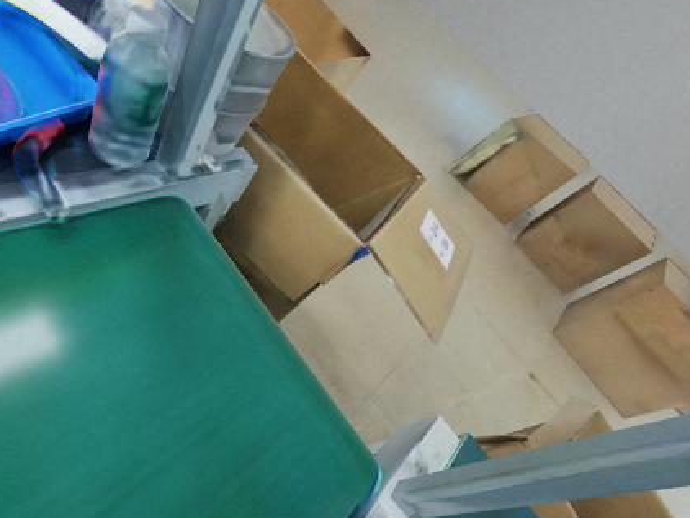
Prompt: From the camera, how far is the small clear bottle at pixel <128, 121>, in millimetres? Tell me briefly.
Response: Around 368 millimeters.

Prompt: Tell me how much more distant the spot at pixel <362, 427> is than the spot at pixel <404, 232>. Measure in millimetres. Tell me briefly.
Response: About 643 millimeters.

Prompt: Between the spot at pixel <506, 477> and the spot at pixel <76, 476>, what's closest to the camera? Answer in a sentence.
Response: The spot at pixel <76, 476> is nearer the lens.

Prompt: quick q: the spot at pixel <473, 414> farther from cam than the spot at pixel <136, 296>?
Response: yes

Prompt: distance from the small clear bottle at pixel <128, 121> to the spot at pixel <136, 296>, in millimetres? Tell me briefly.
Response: Around 178 millimeters.

